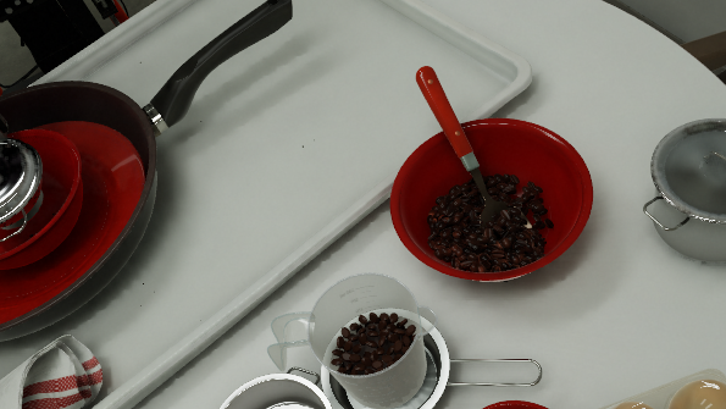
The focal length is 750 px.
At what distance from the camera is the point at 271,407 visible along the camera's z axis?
1.990 feet

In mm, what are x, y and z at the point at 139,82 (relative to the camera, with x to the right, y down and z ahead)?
(-261, -143, 883)

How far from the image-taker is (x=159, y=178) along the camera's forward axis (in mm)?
784

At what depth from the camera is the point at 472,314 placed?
0.618 meters

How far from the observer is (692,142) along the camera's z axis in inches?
23.23

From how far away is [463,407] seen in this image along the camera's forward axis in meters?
0.574

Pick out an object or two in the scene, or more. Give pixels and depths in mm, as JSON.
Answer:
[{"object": "red-handled utensil", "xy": [427, 75], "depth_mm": 655}, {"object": "red bowl", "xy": [428, 175], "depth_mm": 669}, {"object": "clear container", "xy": [361, 294], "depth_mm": 579}]

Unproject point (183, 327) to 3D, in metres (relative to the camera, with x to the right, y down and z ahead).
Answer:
(-0.159, 0.109, 0.668)

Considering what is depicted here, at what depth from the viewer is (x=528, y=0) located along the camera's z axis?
824 millimetres

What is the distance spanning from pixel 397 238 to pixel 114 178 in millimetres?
307

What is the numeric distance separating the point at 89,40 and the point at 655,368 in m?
1.830

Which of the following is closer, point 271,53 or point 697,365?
point 697,365

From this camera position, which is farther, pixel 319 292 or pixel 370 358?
pixel 319 292

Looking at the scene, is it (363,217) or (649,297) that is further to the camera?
(363,217)

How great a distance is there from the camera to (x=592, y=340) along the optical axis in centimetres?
58.3

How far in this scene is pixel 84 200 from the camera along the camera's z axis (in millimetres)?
776

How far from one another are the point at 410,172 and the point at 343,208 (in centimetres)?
8.7

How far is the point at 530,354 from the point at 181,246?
1.125 ft
